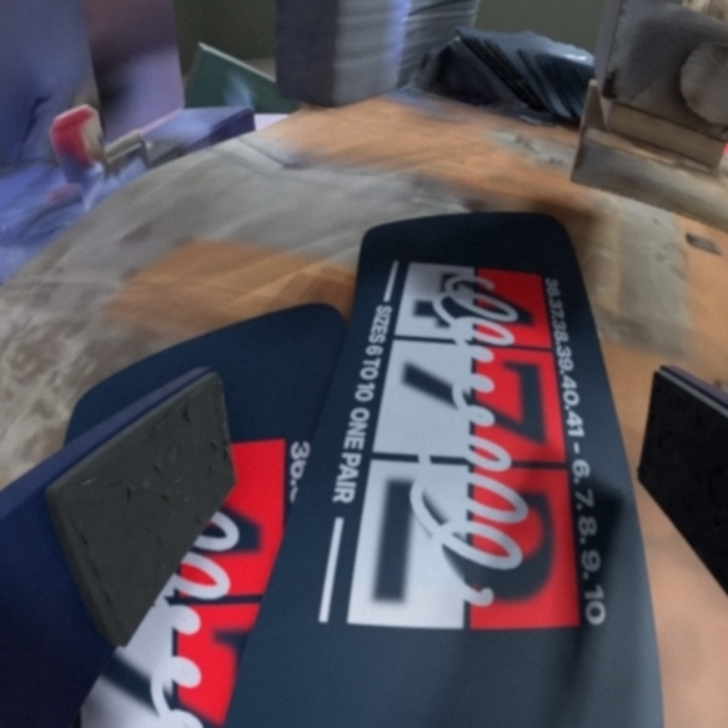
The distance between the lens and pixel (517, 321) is thirteen centimetres.
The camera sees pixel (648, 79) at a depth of nine centimetres.
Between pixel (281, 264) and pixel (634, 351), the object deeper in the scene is pixel (281, 264).
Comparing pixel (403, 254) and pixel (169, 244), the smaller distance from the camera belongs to pixel (403, 254).
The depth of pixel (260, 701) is seven centimetres.
